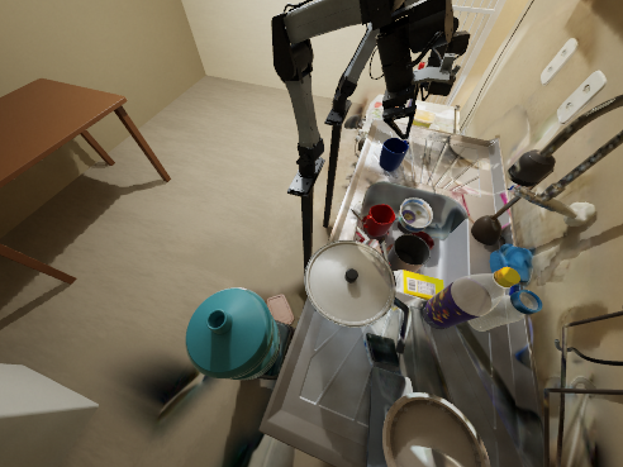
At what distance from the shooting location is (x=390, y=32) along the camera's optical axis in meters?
0.429

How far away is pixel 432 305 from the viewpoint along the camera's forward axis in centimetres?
56.6

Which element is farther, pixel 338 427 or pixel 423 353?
pixel 423 353

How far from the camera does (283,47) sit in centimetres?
53.4

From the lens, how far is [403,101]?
489 mm

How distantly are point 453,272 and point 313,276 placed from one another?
1.754ft

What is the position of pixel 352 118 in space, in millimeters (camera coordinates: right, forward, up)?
(463, 2634, 1305)

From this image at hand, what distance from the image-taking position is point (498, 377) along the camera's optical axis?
1.815 feet

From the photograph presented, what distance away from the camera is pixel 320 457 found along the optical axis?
47.1 cm

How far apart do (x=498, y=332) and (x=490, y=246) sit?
10.53 inches

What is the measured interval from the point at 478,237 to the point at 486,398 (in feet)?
1.428

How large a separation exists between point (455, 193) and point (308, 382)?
0.795 metres

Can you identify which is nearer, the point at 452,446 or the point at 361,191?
the point at 452,446

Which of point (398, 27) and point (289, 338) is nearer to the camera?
point (398, 27)

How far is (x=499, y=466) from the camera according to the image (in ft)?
1.551

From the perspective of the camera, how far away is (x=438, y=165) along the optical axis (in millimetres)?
946

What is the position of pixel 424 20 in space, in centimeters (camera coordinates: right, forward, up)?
(19.2, 39.4, 36.2)
